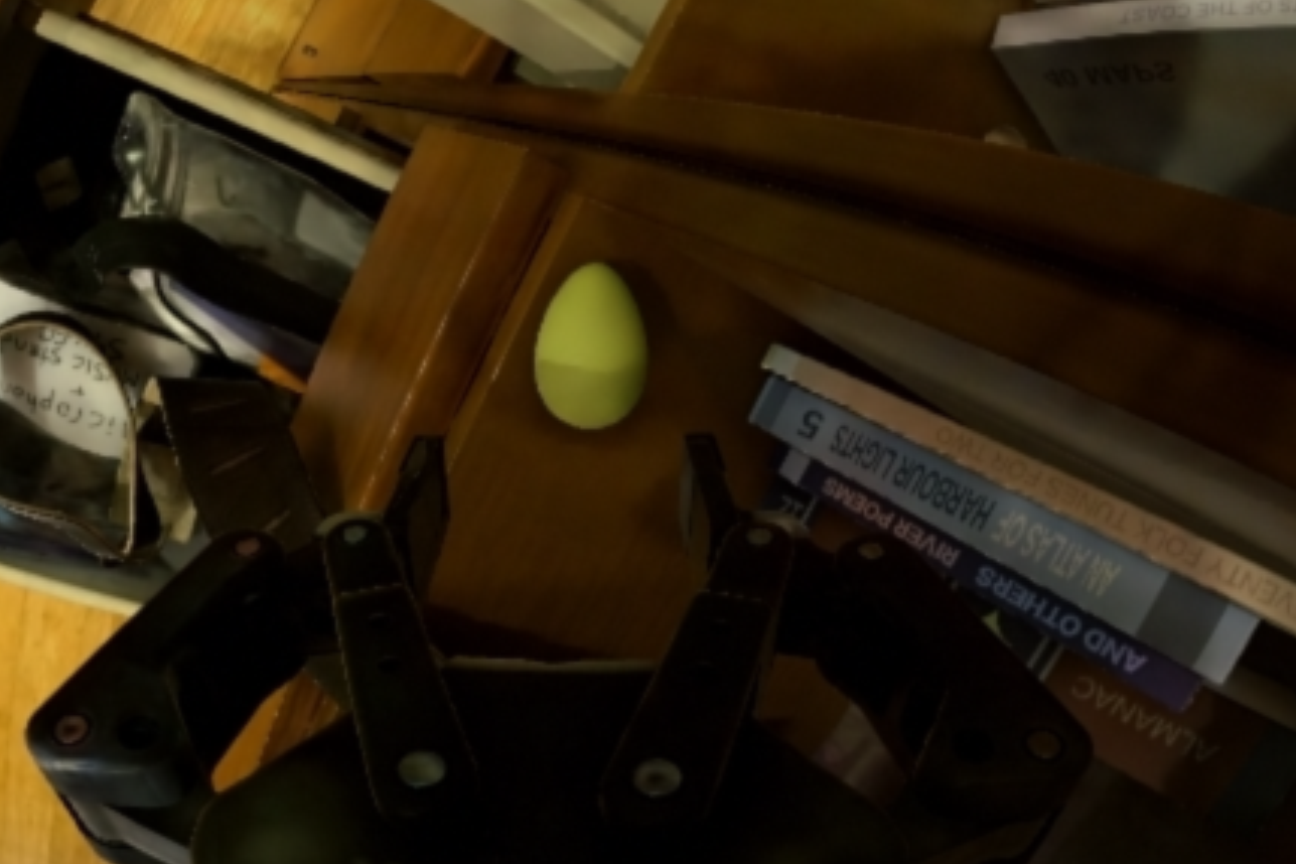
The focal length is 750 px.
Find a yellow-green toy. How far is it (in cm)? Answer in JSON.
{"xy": [575, 364], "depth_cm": 22.7}
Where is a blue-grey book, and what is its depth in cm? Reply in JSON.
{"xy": [968, 502], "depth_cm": 22.3}
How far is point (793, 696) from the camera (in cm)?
42.3
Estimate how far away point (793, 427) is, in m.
0.293
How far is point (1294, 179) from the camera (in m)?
0.274
